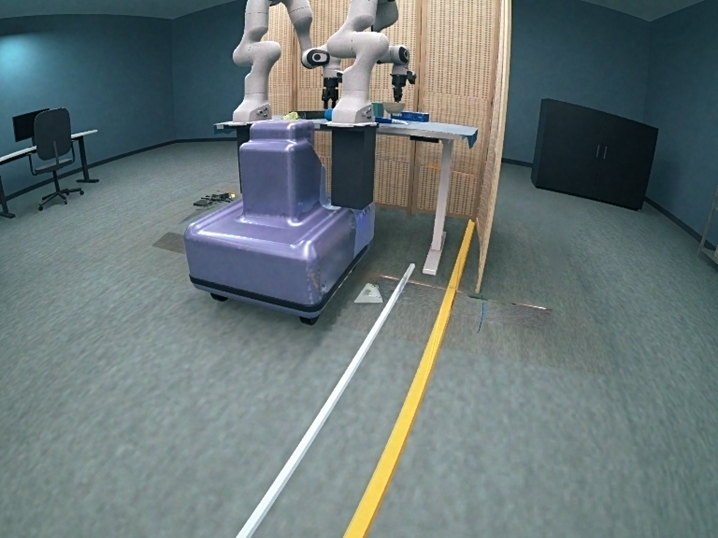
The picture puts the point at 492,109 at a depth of 6.7 feet.
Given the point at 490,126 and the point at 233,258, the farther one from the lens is the point at 490,126.
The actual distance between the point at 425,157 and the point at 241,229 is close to 5.1 feet.
